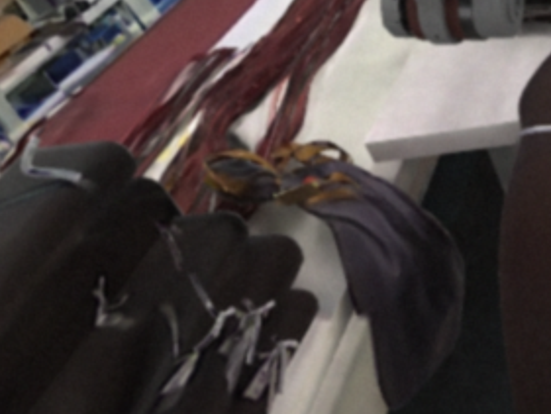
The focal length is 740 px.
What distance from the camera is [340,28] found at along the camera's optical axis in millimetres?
1613

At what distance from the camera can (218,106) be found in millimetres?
1512

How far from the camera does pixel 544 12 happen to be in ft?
3.40

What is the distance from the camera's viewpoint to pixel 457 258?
107.1 centimetres

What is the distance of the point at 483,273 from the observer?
6.215ft

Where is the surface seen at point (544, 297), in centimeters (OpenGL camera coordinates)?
(27.9, -9.4, -74.2)

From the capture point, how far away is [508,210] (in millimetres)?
781

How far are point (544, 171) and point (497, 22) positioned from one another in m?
0.20

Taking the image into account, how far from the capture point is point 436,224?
1060mm

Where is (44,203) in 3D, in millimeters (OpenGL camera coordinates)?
(-253, 6, -876)

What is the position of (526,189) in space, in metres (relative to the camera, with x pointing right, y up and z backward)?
(0.275, 0.019, -0.780)

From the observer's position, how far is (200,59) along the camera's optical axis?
184.9 cm

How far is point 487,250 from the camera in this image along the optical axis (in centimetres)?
195.4
